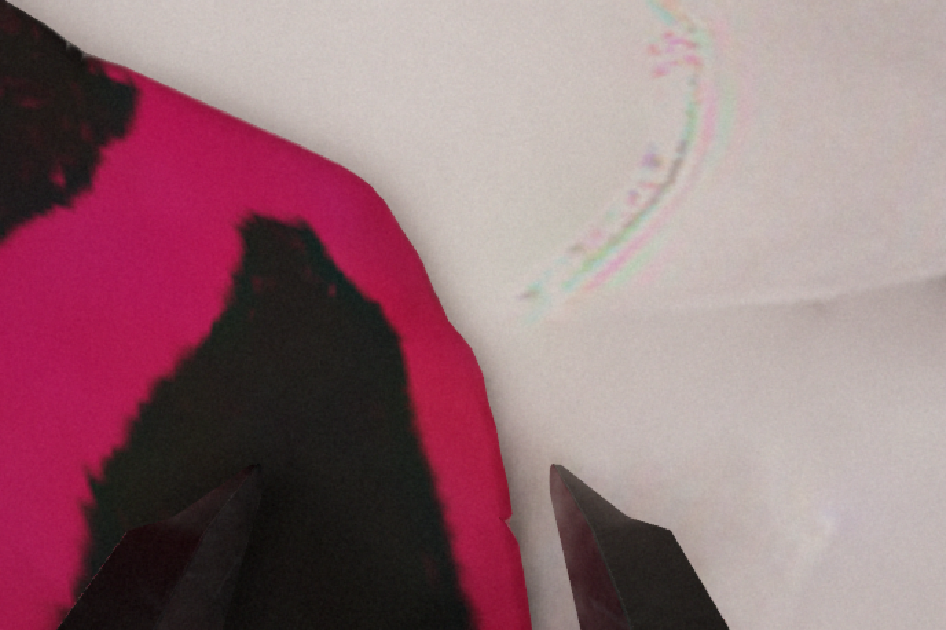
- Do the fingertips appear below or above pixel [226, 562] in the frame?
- Above.
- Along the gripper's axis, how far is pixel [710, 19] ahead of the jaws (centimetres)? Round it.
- 12 centimetres.
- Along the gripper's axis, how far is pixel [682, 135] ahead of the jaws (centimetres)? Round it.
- 9 centimetres.
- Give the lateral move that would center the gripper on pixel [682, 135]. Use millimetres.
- 85 millimetres right.
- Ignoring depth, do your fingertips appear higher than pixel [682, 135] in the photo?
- No.
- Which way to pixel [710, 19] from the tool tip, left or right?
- Right.
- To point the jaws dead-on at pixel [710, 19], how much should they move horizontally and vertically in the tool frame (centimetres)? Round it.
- 10 centimetres right; 10 centimetres up.
